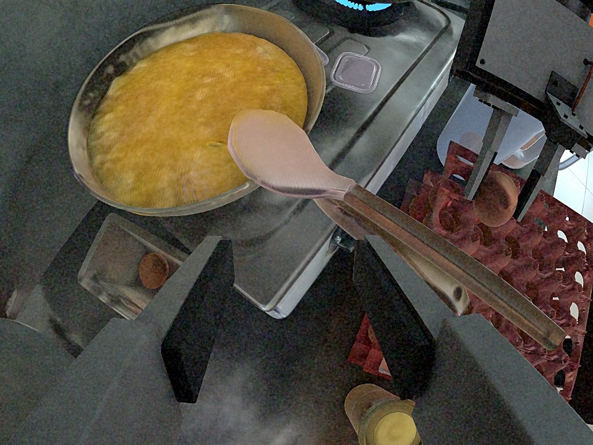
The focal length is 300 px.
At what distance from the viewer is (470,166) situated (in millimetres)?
338

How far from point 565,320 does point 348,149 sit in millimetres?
364

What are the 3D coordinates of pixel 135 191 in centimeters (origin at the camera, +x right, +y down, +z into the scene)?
(-15.6, -3.0, 26.8)

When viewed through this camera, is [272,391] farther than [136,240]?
No

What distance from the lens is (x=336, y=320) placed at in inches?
16.15

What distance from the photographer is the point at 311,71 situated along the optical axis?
0.302 metres

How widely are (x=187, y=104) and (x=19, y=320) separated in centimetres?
51.6

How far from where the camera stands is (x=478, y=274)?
0.538ft

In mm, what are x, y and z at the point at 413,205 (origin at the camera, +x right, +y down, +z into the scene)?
(170, -25, 421)

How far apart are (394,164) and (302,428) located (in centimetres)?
41.2

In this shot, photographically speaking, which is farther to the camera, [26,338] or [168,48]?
[168,48]

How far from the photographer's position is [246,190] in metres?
0.247

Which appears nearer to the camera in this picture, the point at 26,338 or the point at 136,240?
the point at 26,338

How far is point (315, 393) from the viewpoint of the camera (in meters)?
0.376

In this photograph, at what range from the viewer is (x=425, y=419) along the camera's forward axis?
0.037 metres

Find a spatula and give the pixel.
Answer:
(274, 146)

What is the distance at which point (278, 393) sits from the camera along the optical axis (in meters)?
0.375

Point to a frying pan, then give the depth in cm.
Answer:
[257,27], 33.4 cm

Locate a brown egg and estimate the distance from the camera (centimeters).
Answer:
[492,192], 20.6 centimeters

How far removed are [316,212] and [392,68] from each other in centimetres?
28.2
